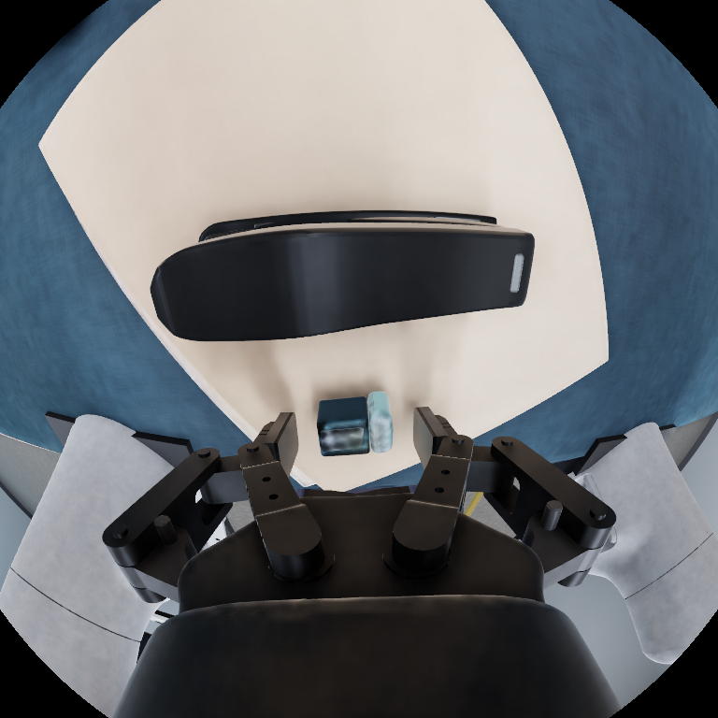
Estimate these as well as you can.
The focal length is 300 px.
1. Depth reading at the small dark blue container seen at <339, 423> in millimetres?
About 137 mm
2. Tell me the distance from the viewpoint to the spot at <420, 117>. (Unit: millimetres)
About 87 mm
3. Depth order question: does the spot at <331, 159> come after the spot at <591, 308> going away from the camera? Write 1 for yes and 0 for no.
0
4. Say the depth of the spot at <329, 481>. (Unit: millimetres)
About 193 mm
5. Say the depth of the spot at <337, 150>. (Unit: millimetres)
About 94 mm
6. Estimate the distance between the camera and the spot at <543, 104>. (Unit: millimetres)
About 79 mm
